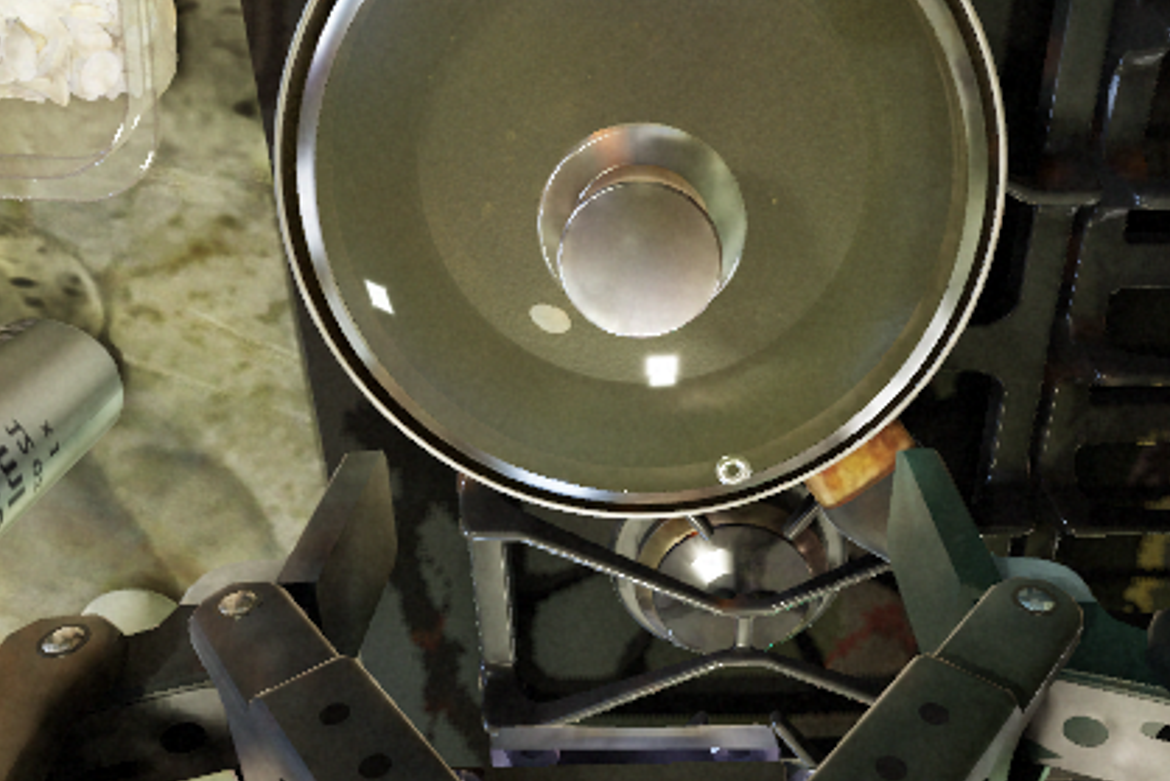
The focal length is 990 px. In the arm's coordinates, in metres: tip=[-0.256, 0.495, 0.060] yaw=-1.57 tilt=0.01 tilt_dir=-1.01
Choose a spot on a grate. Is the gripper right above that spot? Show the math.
Grate: at (1006, 348)
Going straight down, the gripper lands at: (645, 309)
Error right in the picture ≈ 0.134 m
Error up in the picture ≈ -0.059 m
Picture right, in the arm's axes = (cos(yaw), sin(yaw)) = (cos(-1.57), sin(-1.57)) = (0.001, -1.000)
Picture up, in the arm's axes = (-sin(yaw), cos(yaw)) = (1.000, 0.001)
Move = error right × picture right + error up × picture up = 0.134 × (0.001, -1.000) + (-0.059) × (1.000, 0.001) = (-0.059, -0.134) m
New position = tip + move = (-0.256, 0.495) + (-0.059, -0.134) = (-0.315, 0.361) m
Length of the move = √((-0.059)² + (-0.134)²) = 0.146 m
Lined up (within 0.02 m)? 0.146 ≥ 0.02, so no
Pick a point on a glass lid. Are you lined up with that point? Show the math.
Glass lid: at (580, 149)
Going straight down, the gripper lands at: (645, 309)
Error right in the picture ≈ -0.017 m
Error up in the picture ≈ 0.034 m
Picture right, in the arm's axes = (cos(yaw), sin(yaw)) = (cos(-1.57), sin(-1.57)) = (0.001, -1.000)
Picture up, in the arm's axes = (-sin(yaw), cos(yaw)) = (1.000, 0.001)
Move = error right × picture right + error up × picture up = -0.017 × (0.001, -1.000) + 0.034 × (1.000, 0.001) = (0.034, 0.017) m
New position = tip + move = (-0.256, 0.495) + (0.034, 0.017) = (-0.222, 0.512) m
Length of the move = √(0.034² + 0.017²) = 0.038 m
Lined up (within 0.02 m)? 0.038 ≥ 0.02, so no
